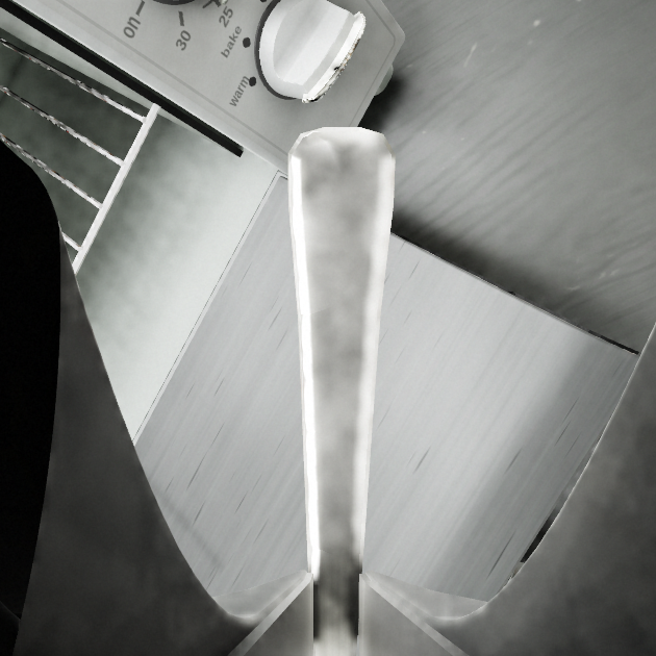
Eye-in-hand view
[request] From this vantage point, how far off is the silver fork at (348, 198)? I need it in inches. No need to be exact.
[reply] 4
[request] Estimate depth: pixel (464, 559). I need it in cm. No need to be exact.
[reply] 18
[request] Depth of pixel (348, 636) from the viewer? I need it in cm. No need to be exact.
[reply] 11
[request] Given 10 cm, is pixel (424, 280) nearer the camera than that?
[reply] no
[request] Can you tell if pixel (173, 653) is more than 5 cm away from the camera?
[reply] no
